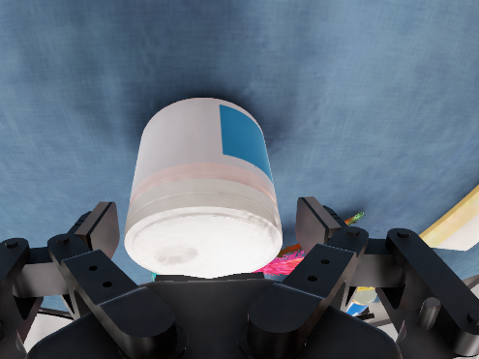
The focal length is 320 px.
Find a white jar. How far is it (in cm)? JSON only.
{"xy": [211, 149], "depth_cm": 13.2}
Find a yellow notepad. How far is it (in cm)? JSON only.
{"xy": [447, 230], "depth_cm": 26.9}
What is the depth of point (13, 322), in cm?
7.2
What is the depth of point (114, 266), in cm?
7.8
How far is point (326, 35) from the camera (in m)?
0.138
